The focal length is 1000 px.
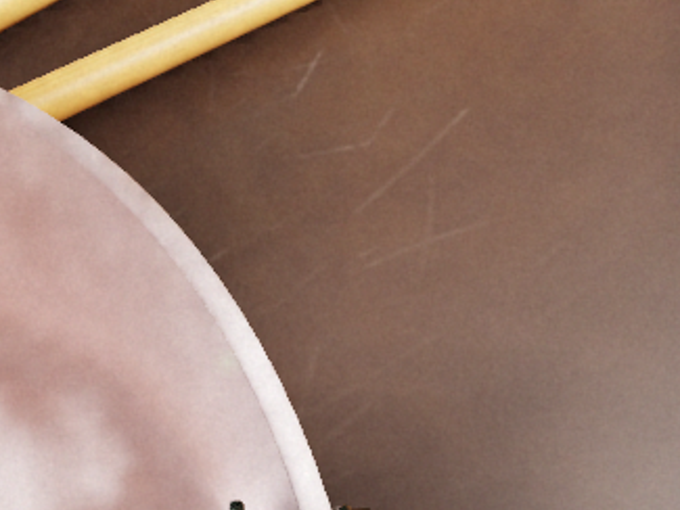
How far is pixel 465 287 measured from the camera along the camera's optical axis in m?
0.125

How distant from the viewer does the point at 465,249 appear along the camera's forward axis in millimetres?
127

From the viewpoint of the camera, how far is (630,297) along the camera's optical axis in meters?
0.123

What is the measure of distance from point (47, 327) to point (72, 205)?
0.106ft

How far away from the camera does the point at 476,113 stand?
13.4cm

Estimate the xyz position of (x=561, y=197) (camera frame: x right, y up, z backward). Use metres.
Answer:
(0.028, 0.007, -0.129)

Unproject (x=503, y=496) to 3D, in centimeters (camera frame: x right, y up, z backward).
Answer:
(1.8, -2.7, -11.6)

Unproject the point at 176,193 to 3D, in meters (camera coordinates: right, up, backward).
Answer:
(-0.022, 0.008, -0.134)

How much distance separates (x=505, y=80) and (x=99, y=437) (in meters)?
0.070

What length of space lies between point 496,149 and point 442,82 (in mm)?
12

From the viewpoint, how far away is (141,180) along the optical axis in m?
0.136

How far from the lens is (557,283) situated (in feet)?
0.408

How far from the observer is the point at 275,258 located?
0.424 ft

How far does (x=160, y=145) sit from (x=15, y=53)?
0.030 metres

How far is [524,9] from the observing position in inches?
5.49

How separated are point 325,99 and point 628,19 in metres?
0.042

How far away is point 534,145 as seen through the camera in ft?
0.432
